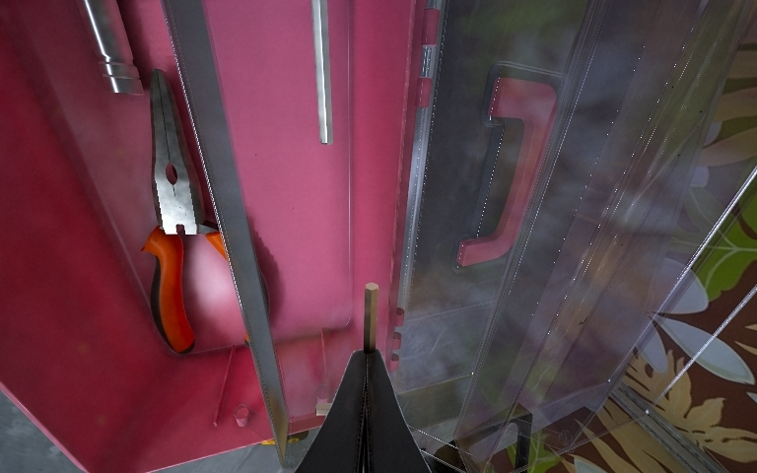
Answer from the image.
[request] Please tell me how far I should go up or down in the gripper's frame to center on the metal cylinder.
A) down: 9.5 cm B) up: 9.5 cm
[reply] B) up: 9.5 cm
[request] How far forward until the jaws are level with the metal cylinder?
A) 12.3 cm B) 6.4 cm
[reply] B) 6.4 cm
[request] To get my fingers lined up with the metal cylinder, which way and how far do I move sideways?
A) left: 10.1 cm B) right: 10.1 cm
[reply] A) left: 10.1 cm
